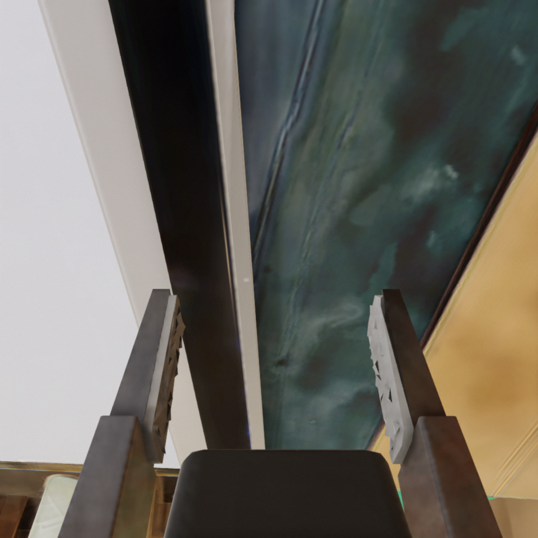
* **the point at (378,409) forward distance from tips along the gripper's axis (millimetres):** 76
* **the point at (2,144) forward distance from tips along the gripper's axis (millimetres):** 75
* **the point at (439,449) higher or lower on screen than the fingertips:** lower
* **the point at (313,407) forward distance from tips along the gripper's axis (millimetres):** 76
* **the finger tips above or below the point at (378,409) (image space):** above
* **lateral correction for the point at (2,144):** left
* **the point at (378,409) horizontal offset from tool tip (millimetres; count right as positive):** 63
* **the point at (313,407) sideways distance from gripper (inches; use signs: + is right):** 1.0
